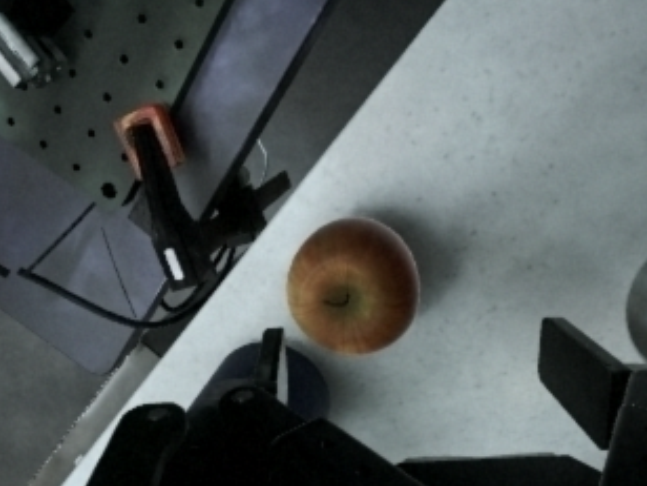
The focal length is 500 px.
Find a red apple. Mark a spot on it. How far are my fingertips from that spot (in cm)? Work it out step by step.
Where the fingertips would meet: at (407, 336), depth ≈ 17.0 cm
Red apple: at (372, 289), depth ≈ 21.4 cm
Forward = object depth − fingertip depth = 21.4 − 17.0 = 4.4 cm
Right of the fingertips ≈ -0.6 cm
Down from the fingertips ≈ -1.1 cm
Distance = √(forward² + right² + down²) = √(4.4² + (-0.6)² + (-1.1)²) = 4.6 cm
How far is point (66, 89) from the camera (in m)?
0.303
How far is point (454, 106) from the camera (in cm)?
23.6
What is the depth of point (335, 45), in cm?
107.5
